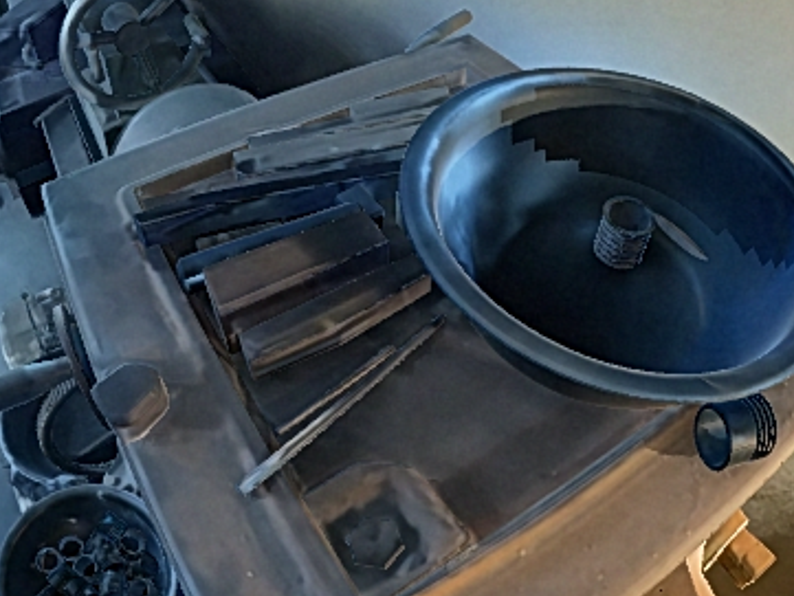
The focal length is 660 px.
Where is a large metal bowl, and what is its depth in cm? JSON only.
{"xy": [614, 333], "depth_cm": 28.9}
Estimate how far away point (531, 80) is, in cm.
32.1
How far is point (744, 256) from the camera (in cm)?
29.0
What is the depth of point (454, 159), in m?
0.31
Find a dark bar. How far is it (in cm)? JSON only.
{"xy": [331, 265], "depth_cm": 29.1}
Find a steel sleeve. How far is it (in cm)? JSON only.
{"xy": [746, 443], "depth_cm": 21.4}
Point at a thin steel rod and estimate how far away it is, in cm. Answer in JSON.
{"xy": [377, 377], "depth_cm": 27.5}
